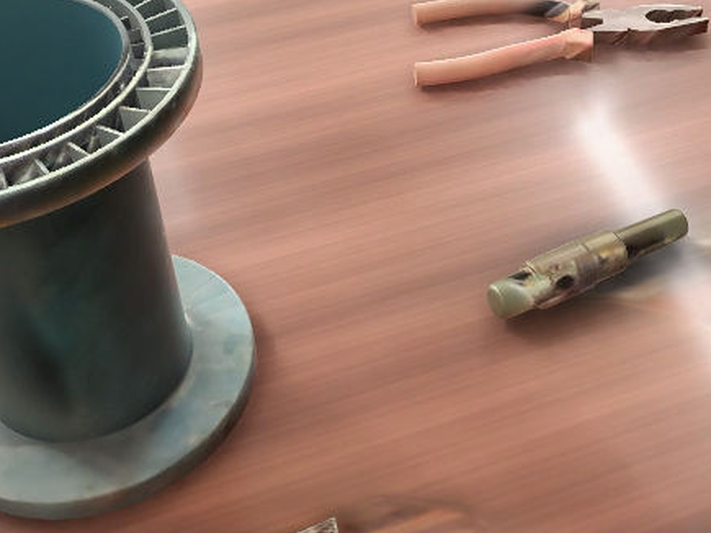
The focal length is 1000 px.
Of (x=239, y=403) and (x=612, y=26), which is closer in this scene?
(x=239, y=403)

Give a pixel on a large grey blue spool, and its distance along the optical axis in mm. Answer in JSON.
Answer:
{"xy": [62, 406], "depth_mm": 417}

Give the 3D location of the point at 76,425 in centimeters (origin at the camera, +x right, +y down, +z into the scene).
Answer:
(-11.7, 6.7, 42.8)

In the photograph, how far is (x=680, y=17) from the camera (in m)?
0.656

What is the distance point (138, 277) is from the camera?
39.7cm

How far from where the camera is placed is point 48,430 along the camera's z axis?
430 millimetres

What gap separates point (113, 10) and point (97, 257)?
9.7cm

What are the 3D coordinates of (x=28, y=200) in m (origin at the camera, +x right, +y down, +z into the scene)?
(-0.099, -0.020, 0.308)

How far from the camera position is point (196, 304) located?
48.9 centimetres

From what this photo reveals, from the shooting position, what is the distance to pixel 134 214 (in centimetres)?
38.2

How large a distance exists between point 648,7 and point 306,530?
43.4 cm

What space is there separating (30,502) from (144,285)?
0.337ft

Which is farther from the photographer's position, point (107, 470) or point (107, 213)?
point (107, 470)

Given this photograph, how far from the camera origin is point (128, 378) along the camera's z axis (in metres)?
0.421

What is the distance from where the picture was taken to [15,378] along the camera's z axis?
405 millimetres

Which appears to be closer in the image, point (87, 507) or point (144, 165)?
point (144, 165)

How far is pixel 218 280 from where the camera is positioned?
501 millimetres

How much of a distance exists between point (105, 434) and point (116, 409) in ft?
0.049

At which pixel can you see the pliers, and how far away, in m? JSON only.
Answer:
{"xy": [574, 44], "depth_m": 0.631}
